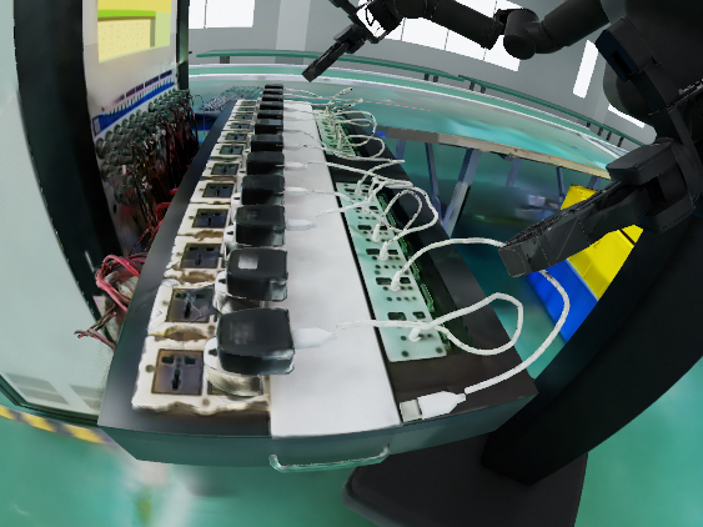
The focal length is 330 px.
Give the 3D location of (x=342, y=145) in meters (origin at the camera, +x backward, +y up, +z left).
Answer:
(-0.657, 0.243, 0.018)

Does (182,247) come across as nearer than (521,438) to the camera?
Yes

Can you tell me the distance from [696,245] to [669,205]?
197 mm

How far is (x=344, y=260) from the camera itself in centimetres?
36.8

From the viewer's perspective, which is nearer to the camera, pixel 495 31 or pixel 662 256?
pixel 662 256

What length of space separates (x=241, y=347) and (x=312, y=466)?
0.139 meters

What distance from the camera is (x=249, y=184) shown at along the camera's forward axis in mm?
350

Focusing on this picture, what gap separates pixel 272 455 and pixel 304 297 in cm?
14.8

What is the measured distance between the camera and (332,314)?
30.6cm

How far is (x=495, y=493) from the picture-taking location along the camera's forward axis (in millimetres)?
594

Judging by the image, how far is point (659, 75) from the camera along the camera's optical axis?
0.466 feet

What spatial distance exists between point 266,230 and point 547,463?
715 mm

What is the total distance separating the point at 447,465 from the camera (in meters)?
0.654

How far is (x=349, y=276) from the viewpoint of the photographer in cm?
35.0

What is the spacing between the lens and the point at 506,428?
24.50 inches

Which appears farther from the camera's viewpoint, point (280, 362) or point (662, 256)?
point (662, 256)

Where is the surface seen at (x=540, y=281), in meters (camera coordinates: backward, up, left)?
(-1.545, -0.098, -0.982)
